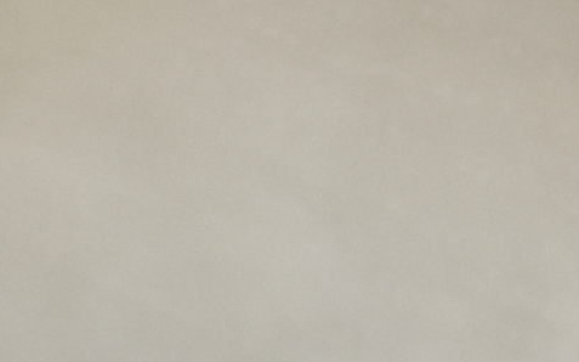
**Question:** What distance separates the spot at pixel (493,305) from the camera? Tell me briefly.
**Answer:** About 201 millimetres.

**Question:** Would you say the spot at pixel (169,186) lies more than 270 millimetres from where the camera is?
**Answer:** no

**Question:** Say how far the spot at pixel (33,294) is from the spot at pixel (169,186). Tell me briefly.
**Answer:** Around 26 millimetres, point to point.

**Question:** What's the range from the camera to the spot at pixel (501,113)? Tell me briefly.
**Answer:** Around 197 millimetres.

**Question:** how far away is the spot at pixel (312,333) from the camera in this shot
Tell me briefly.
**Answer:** It's roughly 198 millimetres from the lens.

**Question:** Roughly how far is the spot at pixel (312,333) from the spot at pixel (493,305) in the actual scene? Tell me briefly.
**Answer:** roughly 29 millimetres

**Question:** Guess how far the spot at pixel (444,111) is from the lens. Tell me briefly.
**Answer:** 196 millimetres or so.

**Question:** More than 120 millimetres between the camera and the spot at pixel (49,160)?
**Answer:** yes

